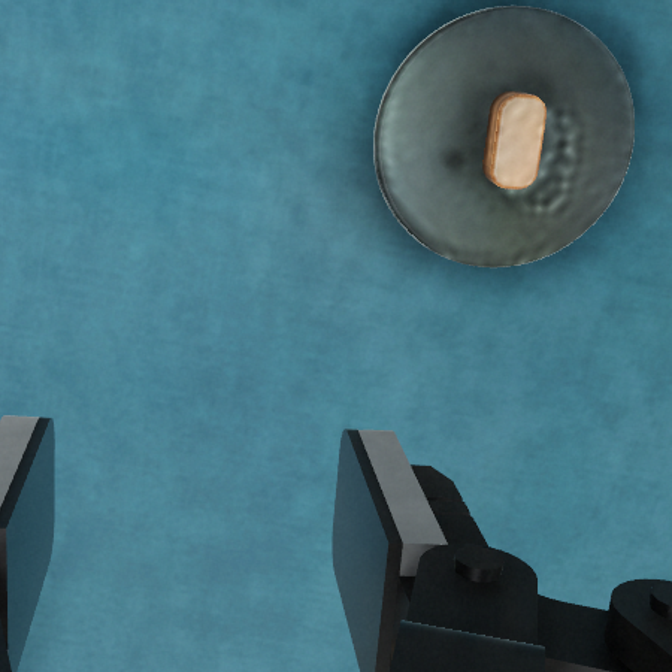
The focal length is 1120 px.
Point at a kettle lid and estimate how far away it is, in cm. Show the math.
Location: (529, 163)
Endpoints: (504, 5), (504, 267)
Apparent size = 267 - 5 = 262 px
Real size: about 6.2 cm
Depth = focal length * real size / apparent size = 1120 * 6.2 / 262 = 26.5 cm
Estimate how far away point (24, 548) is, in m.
0.137
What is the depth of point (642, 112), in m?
0.281
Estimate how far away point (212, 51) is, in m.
0.278
